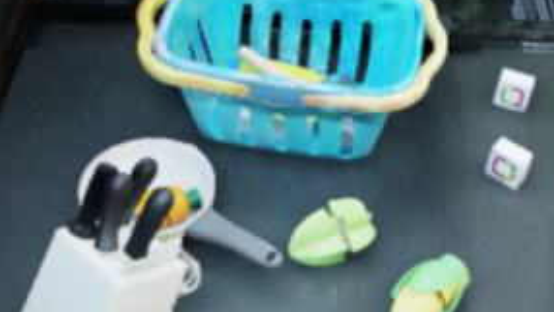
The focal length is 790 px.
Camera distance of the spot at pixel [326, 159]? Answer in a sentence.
The spot at pixel [326, 159] sits about 0.804 meters away.

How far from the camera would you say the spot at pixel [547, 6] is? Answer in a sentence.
It's roughly 0.997 meters from the lens.

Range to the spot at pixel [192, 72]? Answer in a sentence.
Its depth is about 0.701 meters.

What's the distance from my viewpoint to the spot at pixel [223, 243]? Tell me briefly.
Depth: 0.693 meters.

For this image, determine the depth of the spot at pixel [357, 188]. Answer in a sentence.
It's about 0.778 meters away.

